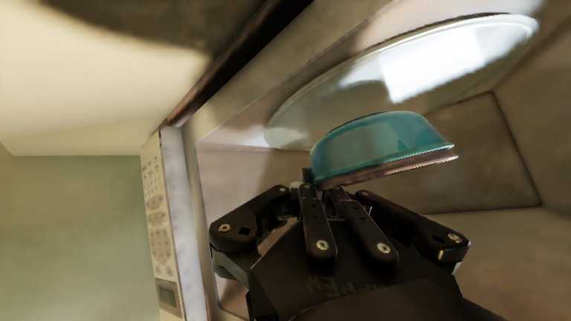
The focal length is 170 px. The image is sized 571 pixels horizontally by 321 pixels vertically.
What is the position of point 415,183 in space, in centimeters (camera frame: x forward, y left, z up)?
(36.9, -28.1, -4.9)

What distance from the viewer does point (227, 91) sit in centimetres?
18.6

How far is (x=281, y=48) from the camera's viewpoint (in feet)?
0.462

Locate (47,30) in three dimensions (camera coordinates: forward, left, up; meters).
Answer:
(0.121, 0.168, 0.092)

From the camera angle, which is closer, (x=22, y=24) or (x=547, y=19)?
(x=22, y=24)

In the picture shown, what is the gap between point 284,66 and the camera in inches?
5.47

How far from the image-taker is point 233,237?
0.250 ft

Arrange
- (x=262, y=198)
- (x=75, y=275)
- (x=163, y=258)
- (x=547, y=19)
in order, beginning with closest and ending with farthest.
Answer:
(x=262, y=198)
(x=547, y=19)
(x=163, y=258)
(x=75, y=275)

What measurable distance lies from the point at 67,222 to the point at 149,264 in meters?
0.153

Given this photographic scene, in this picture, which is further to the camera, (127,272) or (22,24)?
(127,272)

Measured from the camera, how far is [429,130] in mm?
113

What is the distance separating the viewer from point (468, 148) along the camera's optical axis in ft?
1.053

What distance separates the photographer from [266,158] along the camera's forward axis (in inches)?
13.53

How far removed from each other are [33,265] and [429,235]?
49.5cm

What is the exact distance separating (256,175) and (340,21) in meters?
0.248

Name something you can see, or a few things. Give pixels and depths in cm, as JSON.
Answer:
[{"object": "pink bowl", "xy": [421, 162], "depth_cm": 10.0}, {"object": "blue bowl", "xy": [336, 148], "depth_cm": 12.3}]

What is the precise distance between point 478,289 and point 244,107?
26.4cm

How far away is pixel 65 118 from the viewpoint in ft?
0.702
